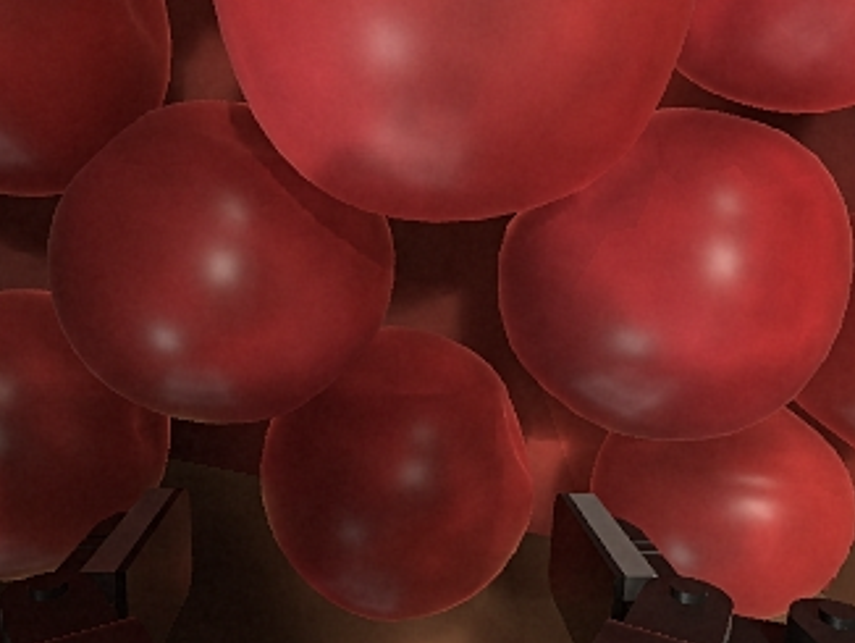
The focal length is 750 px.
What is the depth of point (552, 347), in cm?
14.5
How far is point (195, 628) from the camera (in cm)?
16.4
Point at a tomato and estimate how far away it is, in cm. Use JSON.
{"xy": [413, 442], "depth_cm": 14.4}
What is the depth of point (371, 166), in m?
0.107
